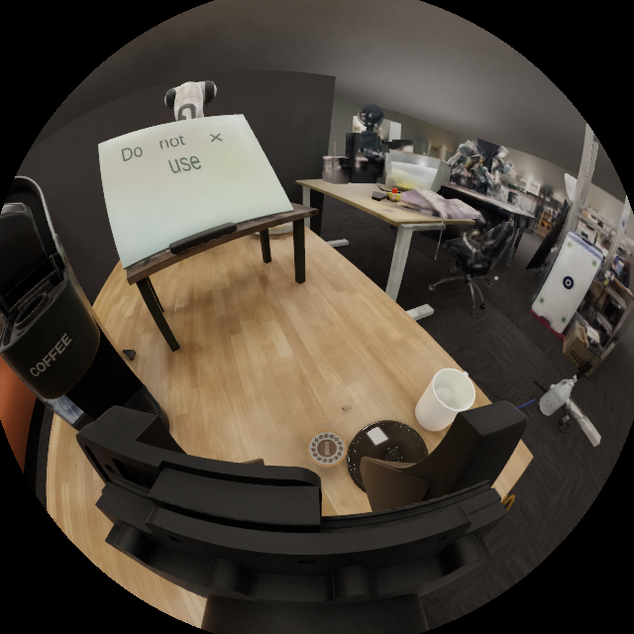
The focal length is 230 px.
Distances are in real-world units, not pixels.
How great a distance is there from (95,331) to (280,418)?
28.4cm

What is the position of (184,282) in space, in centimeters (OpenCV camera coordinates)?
(-40.3, -10.4, 61.5)

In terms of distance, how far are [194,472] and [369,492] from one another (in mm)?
119

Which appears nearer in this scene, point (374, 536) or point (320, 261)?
point (374, 536)

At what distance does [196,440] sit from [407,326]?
46.9cm

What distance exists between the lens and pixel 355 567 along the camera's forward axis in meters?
0.019

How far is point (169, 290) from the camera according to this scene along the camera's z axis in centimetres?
58.5

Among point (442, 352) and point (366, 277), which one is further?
point (366, 277)

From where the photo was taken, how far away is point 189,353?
1.368 ft

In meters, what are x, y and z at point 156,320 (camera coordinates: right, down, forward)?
(-0.301, 0.006, 0.356)

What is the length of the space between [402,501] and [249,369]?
36.6 cm

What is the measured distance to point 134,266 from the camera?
0.987ft

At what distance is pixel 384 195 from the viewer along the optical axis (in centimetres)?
137.1

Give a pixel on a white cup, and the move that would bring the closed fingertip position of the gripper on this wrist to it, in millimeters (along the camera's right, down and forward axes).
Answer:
[450, 400], offset (225, 40, 188)

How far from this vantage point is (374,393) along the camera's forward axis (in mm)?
362

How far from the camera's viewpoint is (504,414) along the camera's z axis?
4.0 centimetres

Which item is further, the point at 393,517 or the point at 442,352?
the point at 442,352

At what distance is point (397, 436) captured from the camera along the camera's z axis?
291mm
